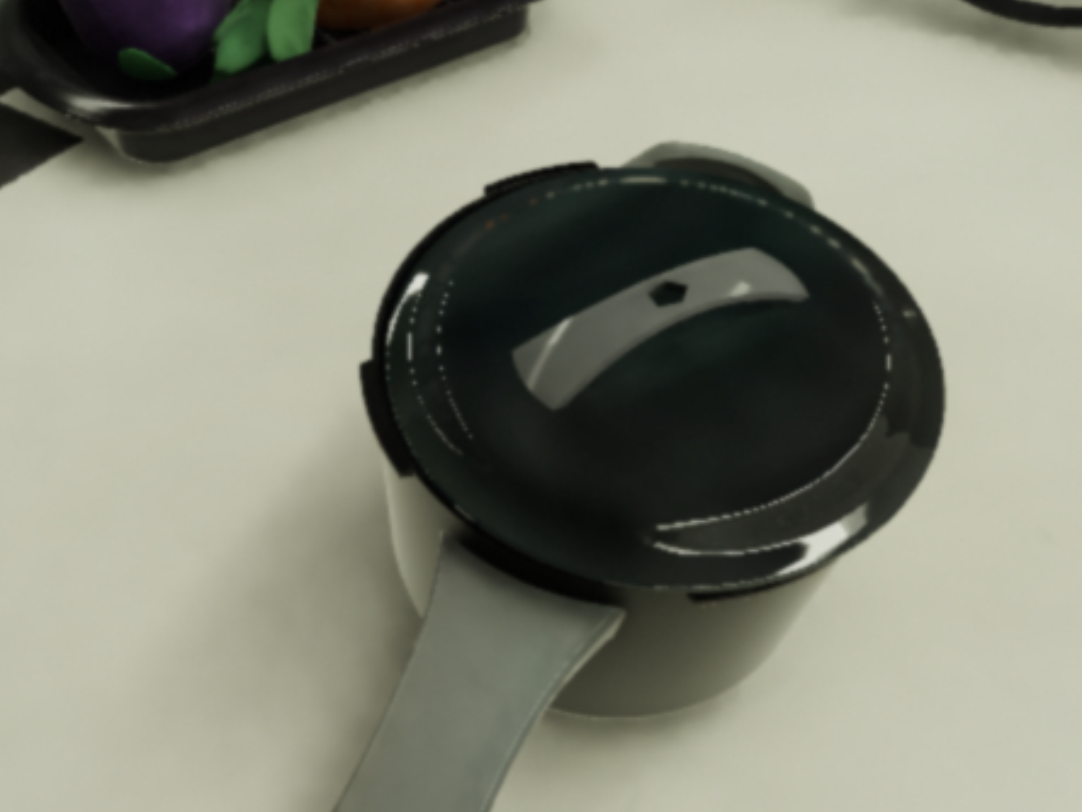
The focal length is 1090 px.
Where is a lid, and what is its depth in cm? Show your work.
Pixel: (728, 317)
Edges: (386, 380), (943, 380)
Size in pixels = 943 - 386 = 557 px
Actual size ≈ 11.1 cm
Distance = focal length · actual size / size in pixels = 1090 · 11.1 / 557 = 21.7 cm
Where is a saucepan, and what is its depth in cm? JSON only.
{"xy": [431, 730], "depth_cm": 18.8}
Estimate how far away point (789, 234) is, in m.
0.239
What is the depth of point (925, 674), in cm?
27.3
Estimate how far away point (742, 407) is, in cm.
20.8
